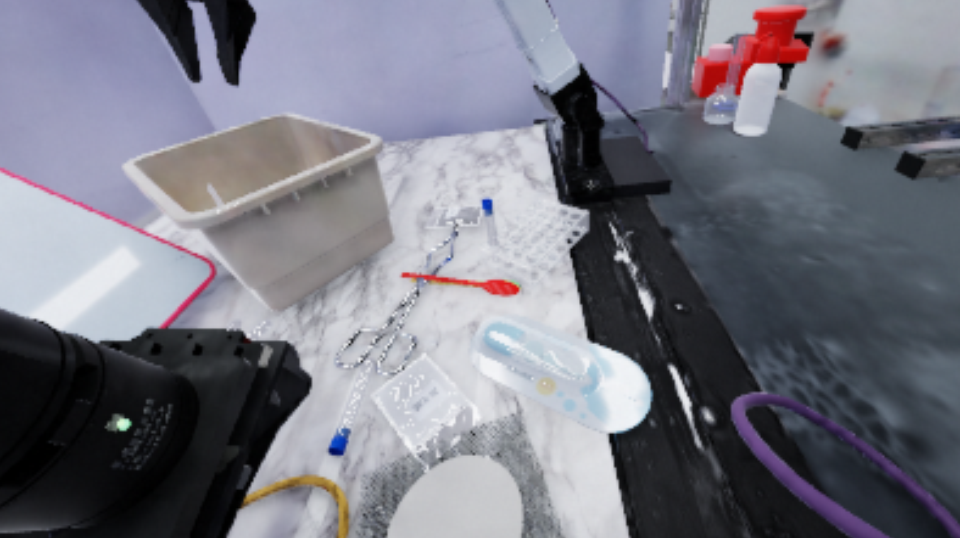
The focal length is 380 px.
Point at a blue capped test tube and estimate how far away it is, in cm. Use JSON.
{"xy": [354, 402], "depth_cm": 31.7}
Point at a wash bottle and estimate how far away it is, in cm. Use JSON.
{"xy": [763, 81], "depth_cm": 64.0}
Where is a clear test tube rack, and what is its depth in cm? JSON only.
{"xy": [517, 269], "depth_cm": 41.7}
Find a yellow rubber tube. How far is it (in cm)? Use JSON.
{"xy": [308, 480], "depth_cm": 27.4}
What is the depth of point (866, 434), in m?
0.268
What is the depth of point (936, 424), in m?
0.268
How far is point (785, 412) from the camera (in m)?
0.285
